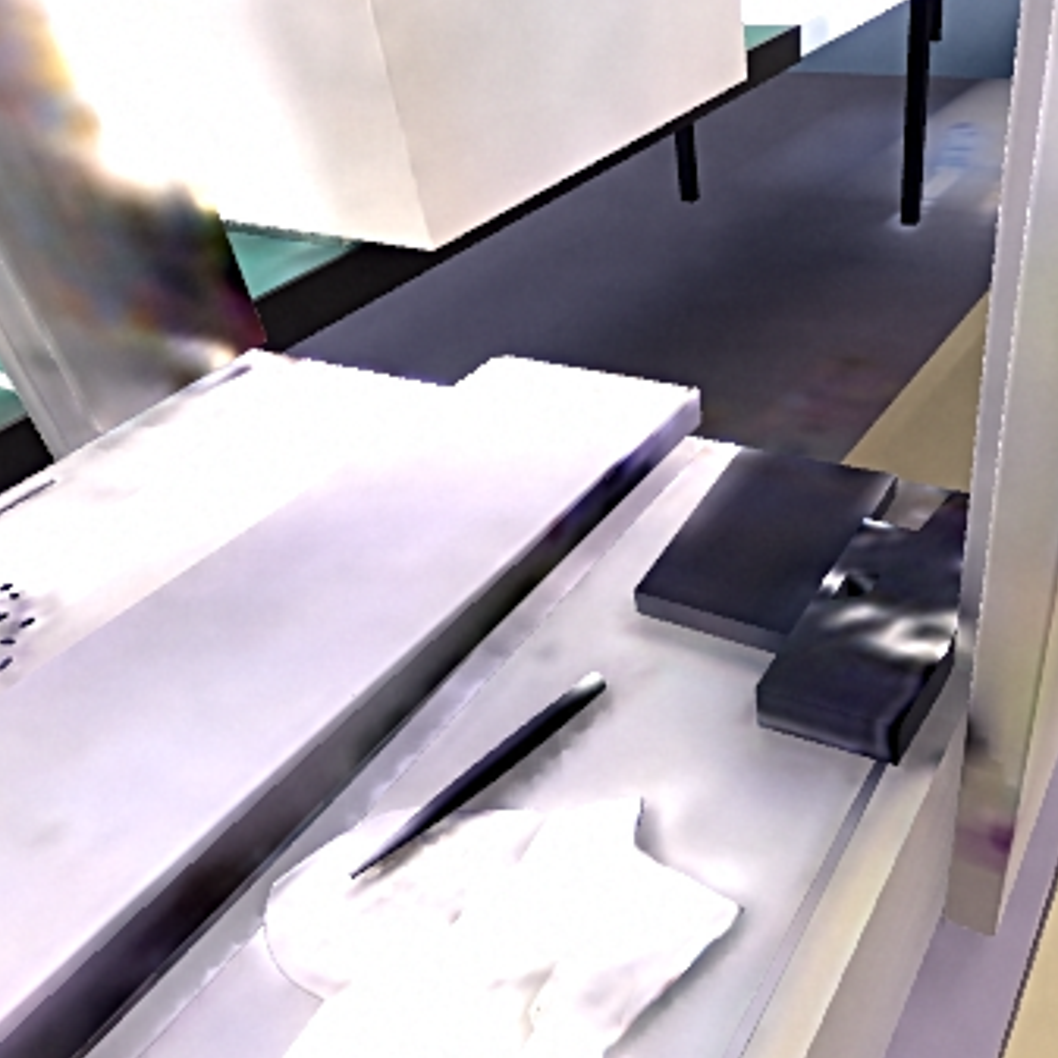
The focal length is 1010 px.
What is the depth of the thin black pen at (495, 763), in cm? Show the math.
True size ≈ 9.6 cm
Edges: (352, 878), (602, 678)
Apparent size = √((602 - 352)² + (878 - 678)²) = 320 px
Distance from the camera = focal length × true size / apparent size = 1010 × 9.6 / 320 = 30.3 cm
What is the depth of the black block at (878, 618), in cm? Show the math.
True size ≈ 4.9 cm
Edges: (822, 585), (953, 662)
Apparent size = √((953 - 822)² + (662 - 585)²) = 152 px
Distance from the camera = focal length × true size / apparent size = 1010 × 4.9 / 152 = 32.6 cm
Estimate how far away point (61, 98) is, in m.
0.445
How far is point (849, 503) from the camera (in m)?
0.382
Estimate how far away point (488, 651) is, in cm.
35.3
